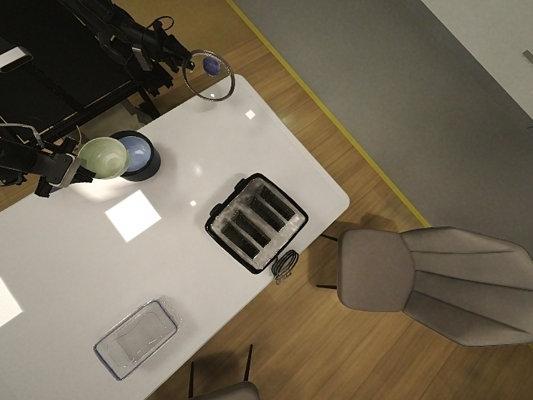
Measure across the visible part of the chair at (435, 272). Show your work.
True size ≈ 47.5 cm
Opposite edges: (423, 324), (447, 226)
Size in pixels = sqrt((447 - 423)^2 + (324 - 226)^2) = 101 px
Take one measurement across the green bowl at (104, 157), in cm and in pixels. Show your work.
True size ≈ 13.5 cm
Opposite edges: (90, 140), (119, 176)
Size in pixels = sqrt((119 - 90)^2 + (176 - 140)^2) = 46 px
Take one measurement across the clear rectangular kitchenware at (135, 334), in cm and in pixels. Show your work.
True size ≈ 13.7 cm
Opposite edges: (123, 318), (152, 355)
Size in pixels = sqrt((152 - 123)^2 + (355 - 318)^2) = 47 px
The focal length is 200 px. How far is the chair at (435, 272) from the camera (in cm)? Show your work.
Distance = focal length * true size / size in pixels = 200 * 47.5 / 101 = 94.1 cm
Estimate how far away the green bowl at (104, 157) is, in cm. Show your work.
Distance = focal length * true size / size in pixels = 200 * 13.5 / 46 = 58.7 cm
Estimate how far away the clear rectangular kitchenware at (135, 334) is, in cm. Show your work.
Distance = focal length * true size / size in pixels = 200 * 13.7 / 47 = 58.3 cm
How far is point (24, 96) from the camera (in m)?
0.798
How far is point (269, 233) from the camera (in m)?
0.610
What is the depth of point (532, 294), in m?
0.756
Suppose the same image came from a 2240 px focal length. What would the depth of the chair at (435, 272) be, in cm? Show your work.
Distance = focal length * true size / size in pixels = 2240 * 47.5 / 101 = 1053.5 cm
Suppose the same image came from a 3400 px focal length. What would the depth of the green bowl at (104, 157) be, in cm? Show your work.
Distance = focal length * true size / size in pixels = 3400 * 13.5 / 46 = 997.8 cm
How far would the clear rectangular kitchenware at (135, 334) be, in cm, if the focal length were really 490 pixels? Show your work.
Distance = focal length * true size / size in pixels = 490 * 13.7 / 47 = 142.8 cm
